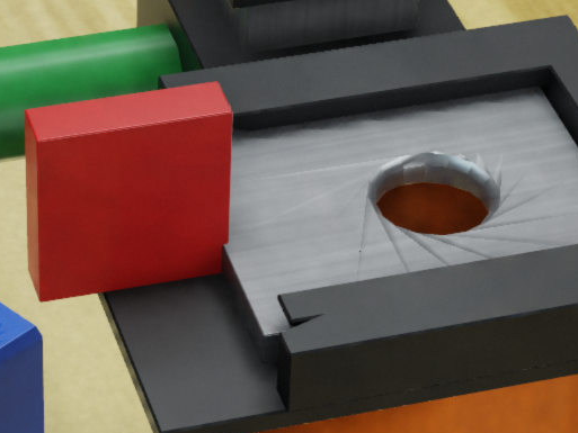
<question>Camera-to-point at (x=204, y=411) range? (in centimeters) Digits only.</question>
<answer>35</answer>
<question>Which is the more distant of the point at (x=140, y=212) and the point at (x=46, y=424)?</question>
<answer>point at (x=46, y=424)</answer>
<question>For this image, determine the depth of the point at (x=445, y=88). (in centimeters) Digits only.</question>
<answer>39</answer>
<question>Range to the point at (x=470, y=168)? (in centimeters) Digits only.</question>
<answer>38</answer>
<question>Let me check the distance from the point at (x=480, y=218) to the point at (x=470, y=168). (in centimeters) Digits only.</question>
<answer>2</answer>
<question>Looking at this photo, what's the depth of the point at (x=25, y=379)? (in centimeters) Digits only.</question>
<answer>57</answer>
